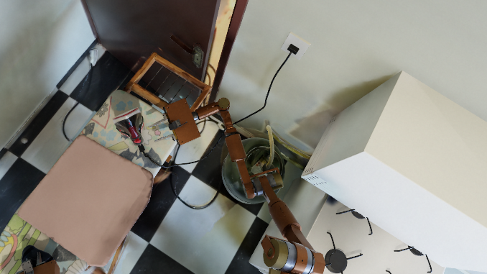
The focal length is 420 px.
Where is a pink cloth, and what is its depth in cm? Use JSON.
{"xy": [108, 201], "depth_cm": 153.7}
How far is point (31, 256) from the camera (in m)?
1.37
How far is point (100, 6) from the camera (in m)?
1.94
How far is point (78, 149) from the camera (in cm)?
158.2
